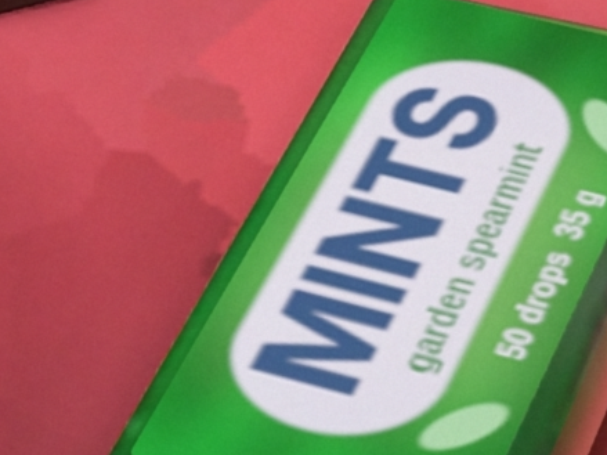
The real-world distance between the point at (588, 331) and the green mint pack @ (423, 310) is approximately 0.7 inches.
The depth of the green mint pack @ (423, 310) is 13.3 inches.
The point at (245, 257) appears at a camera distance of 13.5 inches.
